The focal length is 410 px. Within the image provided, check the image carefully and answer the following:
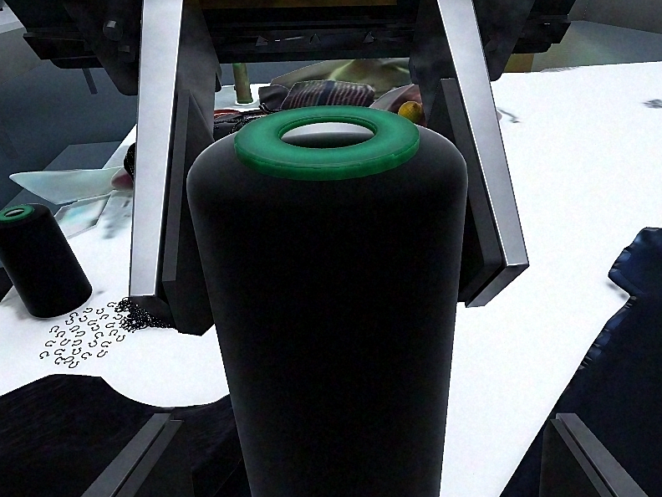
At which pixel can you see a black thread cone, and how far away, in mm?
(336, 461), 76 mm

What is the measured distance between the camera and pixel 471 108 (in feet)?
0.254

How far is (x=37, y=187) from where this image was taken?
61.5 centimetres

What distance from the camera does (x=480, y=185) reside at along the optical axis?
71mm

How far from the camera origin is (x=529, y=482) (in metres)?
0.278

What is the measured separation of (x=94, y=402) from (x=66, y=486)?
0.094m

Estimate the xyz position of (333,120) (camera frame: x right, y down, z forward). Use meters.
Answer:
(0.001, -0.023, 0.075)

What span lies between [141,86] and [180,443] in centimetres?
7.3

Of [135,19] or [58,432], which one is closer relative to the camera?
[135,19]

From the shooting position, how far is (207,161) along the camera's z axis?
6.7cm

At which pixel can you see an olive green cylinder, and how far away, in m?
(241, 92), 1.107 m

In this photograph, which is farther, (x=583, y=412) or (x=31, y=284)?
(x=31, y=284)

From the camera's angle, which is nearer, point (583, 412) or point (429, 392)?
point (429, 392)

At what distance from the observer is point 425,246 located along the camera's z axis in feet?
0.189

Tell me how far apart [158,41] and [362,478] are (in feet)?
0.310

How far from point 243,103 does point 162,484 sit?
1138mm

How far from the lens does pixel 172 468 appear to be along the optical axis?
0.292ft

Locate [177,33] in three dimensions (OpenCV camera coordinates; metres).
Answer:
(-0.030, -0.043, 0.086)

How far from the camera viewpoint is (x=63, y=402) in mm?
312
